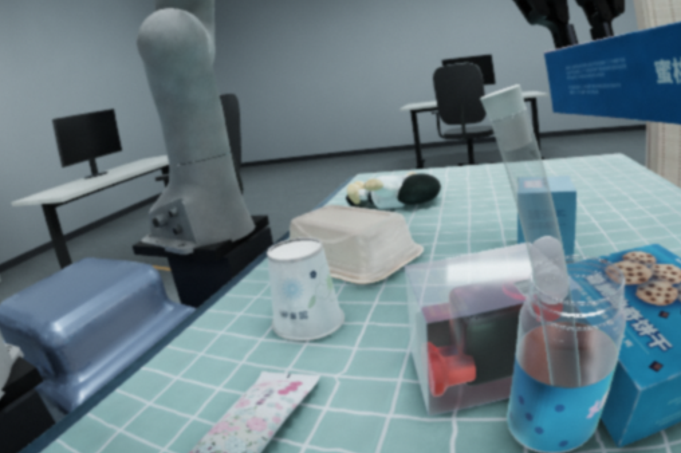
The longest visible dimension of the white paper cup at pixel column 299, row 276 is 103 millimeters.
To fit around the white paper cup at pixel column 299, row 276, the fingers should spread 59 millimeters.
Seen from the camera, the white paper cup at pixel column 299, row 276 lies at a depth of 349 millimeters.
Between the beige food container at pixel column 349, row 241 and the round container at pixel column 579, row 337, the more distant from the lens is the beige food container.
